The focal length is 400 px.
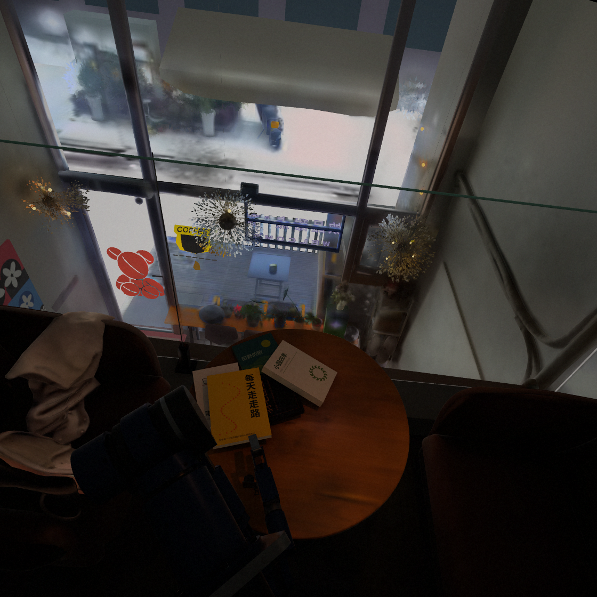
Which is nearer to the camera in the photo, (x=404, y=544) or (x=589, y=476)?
(x=589, y=476)

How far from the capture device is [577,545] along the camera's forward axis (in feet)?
4.392

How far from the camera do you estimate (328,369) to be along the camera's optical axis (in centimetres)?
133.5

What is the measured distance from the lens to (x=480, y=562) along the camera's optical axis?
1278mm

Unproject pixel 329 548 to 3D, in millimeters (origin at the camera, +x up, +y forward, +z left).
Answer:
(-1038, 1636, -130)

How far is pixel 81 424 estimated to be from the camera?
1462 mm

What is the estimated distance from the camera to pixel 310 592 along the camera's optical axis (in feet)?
1.404

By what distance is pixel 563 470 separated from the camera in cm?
147.0

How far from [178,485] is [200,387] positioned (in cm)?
76.7

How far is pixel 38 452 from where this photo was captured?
1.232 metres

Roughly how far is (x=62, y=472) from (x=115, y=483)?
32.49 inches

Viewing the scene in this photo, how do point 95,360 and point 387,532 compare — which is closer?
point 95,360

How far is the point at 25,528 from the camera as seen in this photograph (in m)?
1.080

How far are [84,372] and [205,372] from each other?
0.502 metres

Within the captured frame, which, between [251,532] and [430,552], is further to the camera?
[430,552]

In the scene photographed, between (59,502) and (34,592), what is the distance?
0.531 metres

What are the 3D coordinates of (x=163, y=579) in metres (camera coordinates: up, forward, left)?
(-1.075, 1.518, 0.512)
